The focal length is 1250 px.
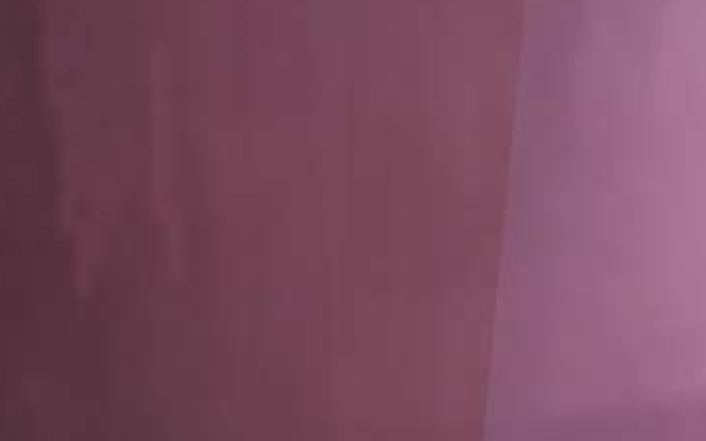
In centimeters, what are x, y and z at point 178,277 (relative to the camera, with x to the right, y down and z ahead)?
(-0.5, 0.2, 3.3)

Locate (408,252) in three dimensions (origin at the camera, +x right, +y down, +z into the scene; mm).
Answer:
(1, 1, 32)

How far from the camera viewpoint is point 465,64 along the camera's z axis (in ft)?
0.095

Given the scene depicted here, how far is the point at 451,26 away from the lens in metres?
0.028

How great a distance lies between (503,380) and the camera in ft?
0.114

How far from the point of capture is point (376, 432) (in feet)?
0.117

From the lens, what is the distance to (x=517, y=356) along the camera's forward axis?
0.034 m

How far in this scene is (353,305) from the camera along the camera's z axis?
3.3 centimetres

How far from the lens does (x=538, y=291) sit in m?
0.033

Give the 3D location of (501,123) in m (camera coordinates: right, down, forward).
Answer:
(0.004, -0.002, 0.030)

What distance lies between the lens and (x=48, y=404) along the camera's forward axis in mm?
38

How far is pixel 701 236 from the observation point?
0.033 meters
